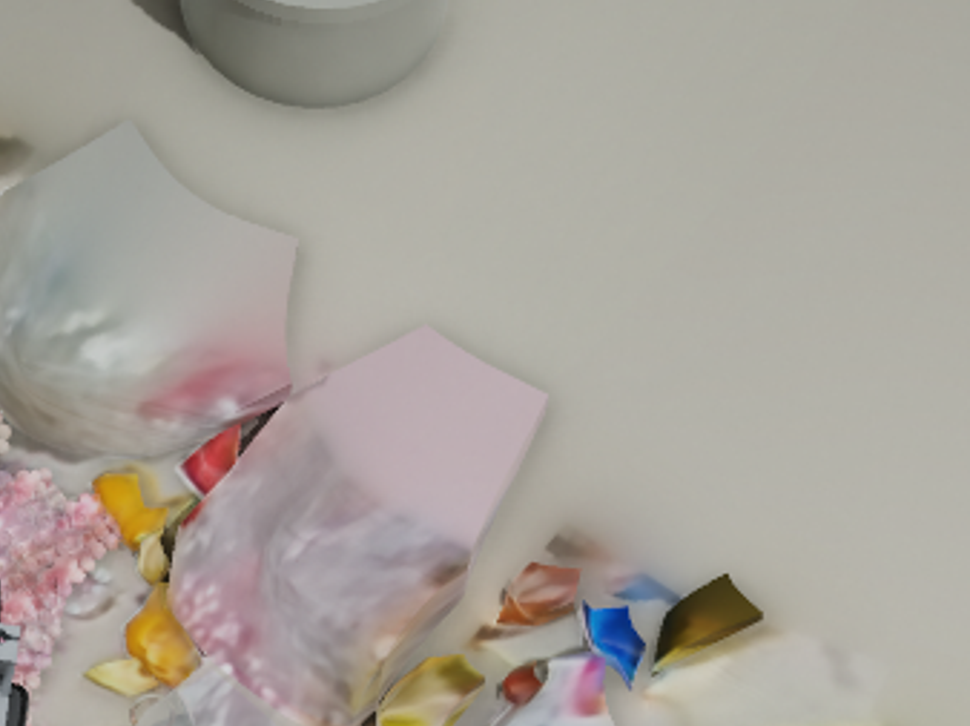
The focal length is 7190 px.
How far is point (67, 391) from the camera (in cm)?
358.3
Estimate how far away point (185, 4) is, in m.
3.71
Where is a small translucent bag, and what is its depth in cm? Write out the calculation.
Pixel: (81, 314)
Edge pixels: (41, 441), (209, 204)
Size in the image = √((209 - 41)² + (441 - 204)²) = 291 px
Physical size ≈ 15.4 cm
Depth = focal length · physical size / size in the image = 7190 · 15.4 / 291 = 380.5 cm
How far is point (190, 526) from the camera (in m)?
3.57
